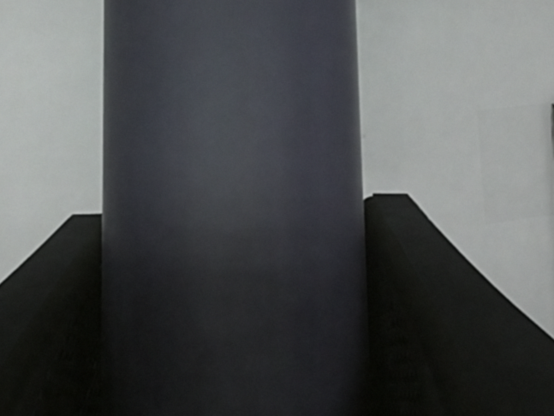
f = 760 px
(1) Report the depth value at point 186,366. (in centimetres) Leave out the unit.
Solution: 7.1
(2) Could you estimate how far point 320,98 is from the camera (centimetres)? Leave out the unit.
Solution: 7.7
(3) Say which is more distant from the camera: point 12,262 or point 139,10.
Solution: point 12,262
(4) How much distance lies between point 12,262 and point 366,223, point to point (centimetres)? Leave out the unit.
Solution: 24.1
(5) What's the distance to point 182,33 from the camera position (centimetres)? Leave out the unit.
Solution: 7.5
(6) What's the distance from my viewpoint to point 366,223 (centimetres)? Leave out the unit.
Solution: 8.4
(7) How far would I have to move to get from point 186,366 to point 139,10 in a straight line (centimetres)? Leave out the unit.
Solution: 3.6
